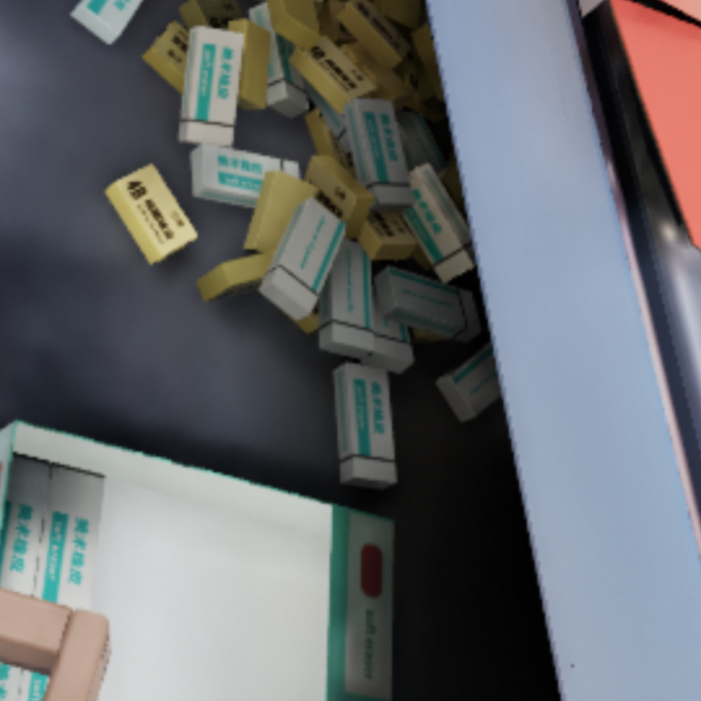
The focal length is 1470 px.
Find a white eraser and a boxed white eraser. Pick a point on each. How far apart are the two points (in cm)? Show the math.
White eraser: at (455, 255), depth ≈ 66.3 cm
Boxed white eraser: at (63, 549), depth ≈ 52.4 cm
Gap across the image ≈ 18.4 cm
Depth gap = 66.3 - 52.4 = 13.9 cm
Distance = √(gap across the image² + depth gap²) = √(18.4² + 13.9²) = 23.1 cm
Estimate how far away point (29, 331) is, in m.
0.570
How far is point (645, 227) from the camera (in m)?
0.272
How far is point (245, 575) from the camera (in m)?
0.572
